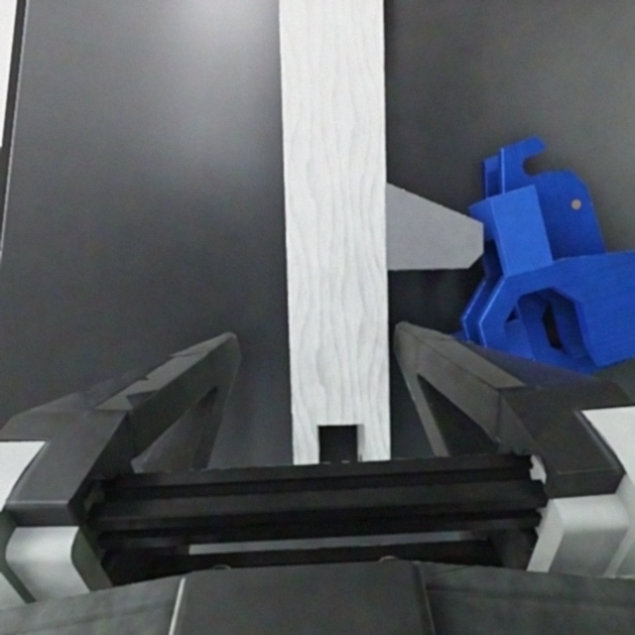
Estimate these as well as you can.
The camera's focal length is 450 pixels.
Which lies at a shorter distance from the camera: the spot at pixel (158, 551) or the post at (326, 215)?
the spot at pixel (158, 551)
Order the spot at pixel (63, 613) and the spot at pixel (20, 37) by distance to the camera: which is closest?
the spot at pixel (63, 613)
How far off is the post at (326, 215) from the spot at pixel (380, 63)?
around 2.1 inches
How far would I have to move to get from the spot at pixel (158, 392) to the spot at pixel (20, 37) in a straight line?
around 6.5 inches
does the spot at pixel (413, 530) sit further than 6 inches away from the lens
True or false?
false
